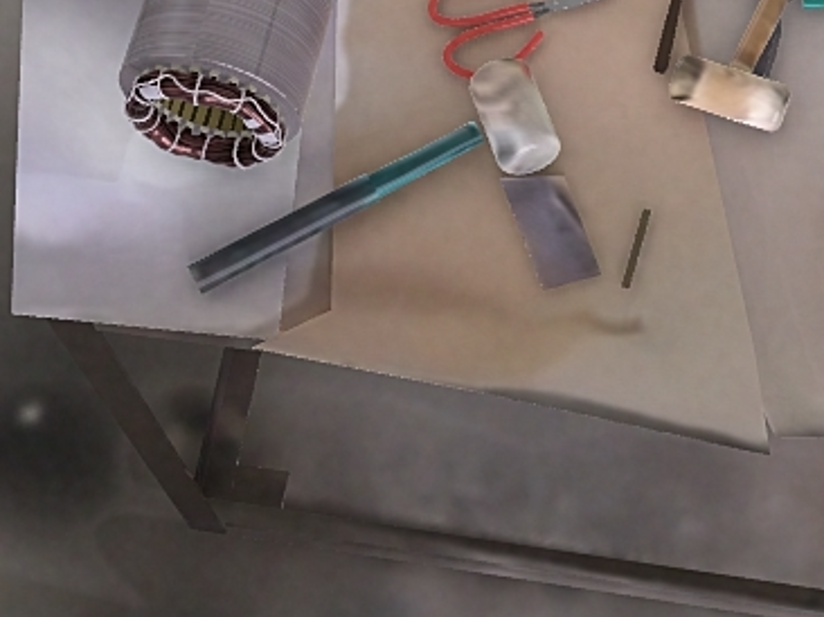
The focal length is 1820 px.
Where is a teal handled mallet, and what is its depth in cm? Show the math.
Position in the image: (210, 269)
Endpoints: (194, 280), (479, 129)
Apparent size = √((479 − 194)² + (280 − 129)²) = 323 px
Physical size ≈ 24.8 cm
Depth = focal length × physical size ÷ apparent size = 1820 × 24.8 ÷ 323 = 139.7 cm
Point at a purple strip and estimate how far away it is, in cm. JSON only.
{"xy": [554, 230], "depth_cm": 138.4}
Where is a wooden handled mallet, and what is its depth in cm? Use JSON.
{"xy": [766, 111], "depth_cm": 137.2}
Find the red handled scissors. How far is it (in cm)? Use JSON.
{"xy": [559, 5], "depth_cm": 147.2}
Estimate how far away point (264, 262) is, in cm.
141.5
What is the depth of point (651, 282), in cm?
135.7
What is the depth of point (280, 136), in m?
1.37
